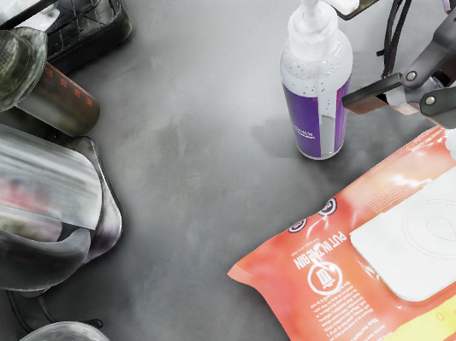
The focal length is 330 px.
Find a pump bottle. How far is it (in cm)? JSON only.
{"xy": [304, 76], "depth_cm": 20.4}
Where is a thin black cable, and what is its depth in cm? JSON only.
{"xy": [20, 317], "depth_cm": 38.8}
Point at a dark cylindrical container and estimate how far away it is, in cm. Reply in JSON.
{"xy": [42, 83], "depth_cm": 36.0}
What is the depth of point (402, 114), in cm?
32.4
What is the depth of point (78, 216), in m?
0.346
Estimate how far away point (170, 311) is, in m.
0.339
